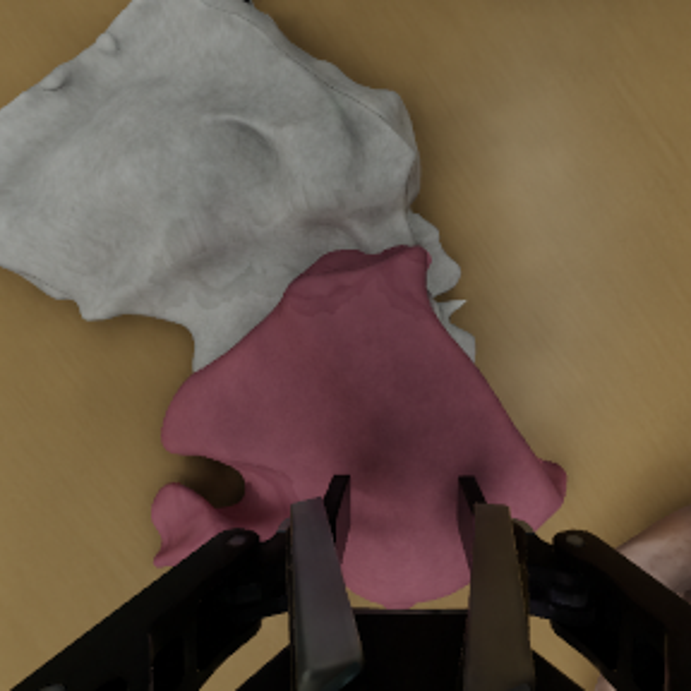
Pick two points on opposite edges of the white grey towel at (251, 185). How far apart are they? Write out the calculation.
Real size ≈ 14.3 cm
Opposite edges: (178, 323), (319, 60)
Apparent size = √((319 − 178)² + (323 − 60)²) = 298 px
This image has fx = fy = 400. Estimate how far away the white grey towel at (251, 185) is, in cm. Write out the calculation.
Distance from the camera = focal length × real size / apparent size = 400 × 14.3 / 298 = 19.2 cm
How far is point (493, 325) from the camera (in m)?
0.222
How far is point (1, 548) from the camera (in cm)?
22.9
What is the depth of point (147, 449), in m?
0.225
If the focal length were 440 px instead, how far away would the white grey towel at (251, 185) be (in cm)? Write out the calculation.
Distance from the camera = focal length × real size / apparent size = 440 × 14.3 / 298 = 21.1 cm
